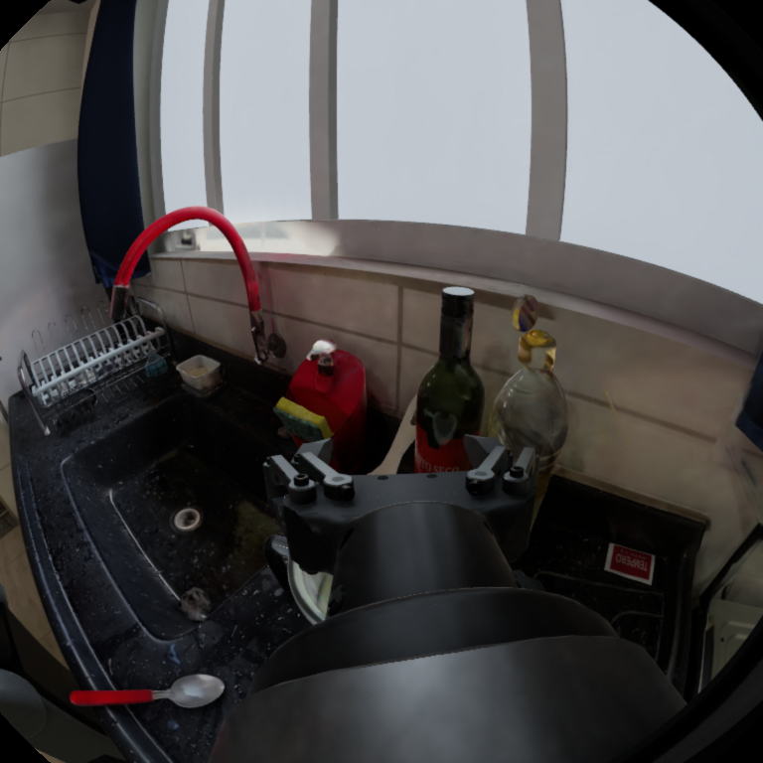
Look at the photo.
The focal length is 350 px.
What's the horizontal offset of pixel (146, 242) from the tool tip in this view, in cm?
Something like 32.9cm left.
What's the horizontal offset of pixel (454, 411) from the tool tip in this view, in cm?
Something like 5.9cm right.
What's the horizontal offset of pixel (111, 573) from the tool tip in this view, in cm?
Something like 37.8cm left.
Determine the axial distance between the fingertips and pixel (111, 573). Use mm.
61mm more.
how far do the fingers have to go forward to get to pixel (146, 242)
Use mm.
166mm forward.
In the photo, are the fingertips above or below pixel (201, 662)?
The fingertips appear above pixel (201, 662) in the photo.
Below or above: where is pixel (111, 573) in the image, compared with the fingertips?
In the image, pixel (111, 573) is below the fingertips.
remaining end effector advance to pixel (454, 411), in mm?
Pixel (454, 411) is 91mm ahead.
